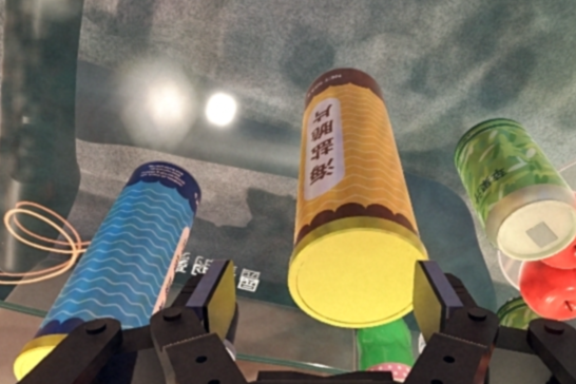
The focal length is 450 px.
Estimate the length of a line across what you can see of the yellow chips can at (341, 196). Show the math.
True span ≈ 6.4 cm
Endpoints: (297, 192), (410, 203)
Span in pixels = sqrt((410 - 297)^2 + (203 - 192)^2) = 114 px
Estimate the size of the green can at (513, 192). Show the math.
True span ≈ 12.0 cm
Endpoints: (467, 131), (558, 252)
Span in pixels = sqrt((558 - 467)^2 + (252 - 131)^2) = 151 px
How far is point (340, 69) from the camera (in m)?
0.35
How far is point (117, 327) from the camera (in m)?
0.12
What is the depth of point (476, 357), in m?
0.10
